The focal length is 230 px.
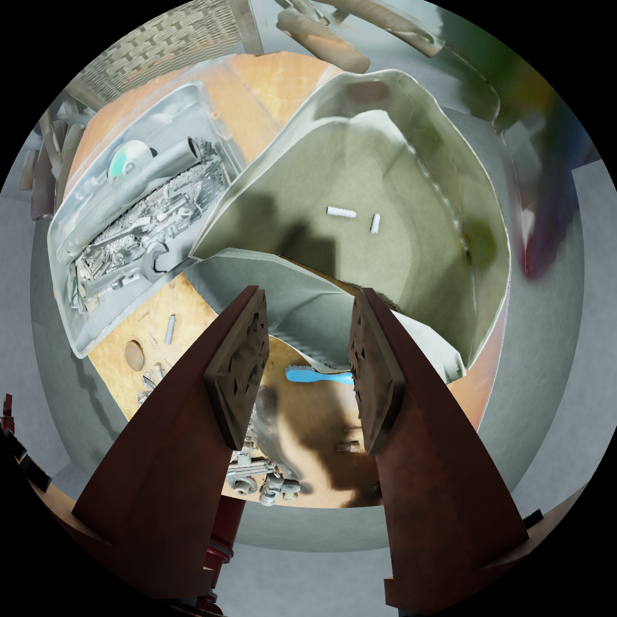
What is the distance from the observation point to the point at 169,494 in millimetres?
17

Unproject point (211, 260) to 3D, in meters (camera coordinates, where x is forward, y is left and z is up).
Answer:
(0.122, 0.057, 0.028)

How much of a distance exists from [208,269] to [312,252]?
6.06 inches

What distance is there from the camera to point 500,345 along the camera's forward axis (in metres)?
0.266

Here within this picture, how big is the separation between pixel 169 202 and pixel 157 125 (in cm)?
16.5

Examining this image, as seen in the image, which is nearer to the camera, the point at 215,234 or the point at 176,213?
the point at 215,234

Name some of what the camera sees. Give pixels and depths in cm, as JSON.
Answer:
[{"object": "open end wrench", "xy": [146, 262], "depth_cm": 24.3}, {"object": "blue toothbrush", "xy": [301, 375], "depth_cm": 25.7}, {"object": "grey metal pipe", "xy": [142, 181], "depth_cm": 20.0}]

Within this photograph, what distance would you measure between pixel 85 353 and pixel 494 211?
0.538 m

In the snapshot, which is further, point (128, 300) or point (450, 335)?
point (128, 300)

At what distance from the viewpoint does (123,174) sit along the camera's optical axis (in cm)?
21.2

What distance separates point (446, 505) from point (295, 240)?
0.855ft

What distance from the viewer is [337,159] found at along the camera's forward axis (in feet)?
0.773

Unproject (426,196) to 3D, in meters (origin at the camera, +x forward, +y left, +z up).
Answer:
(0.207, -0.130, 0.124)

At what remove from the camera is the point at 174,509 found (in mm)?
17

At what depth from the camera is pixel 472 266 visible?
17.7 cm

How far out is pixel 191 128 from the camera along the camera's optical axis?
23.4 centimetres

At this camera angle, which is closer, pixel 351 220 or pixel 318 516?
pixel 351 220

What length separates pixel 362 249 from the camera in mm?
253
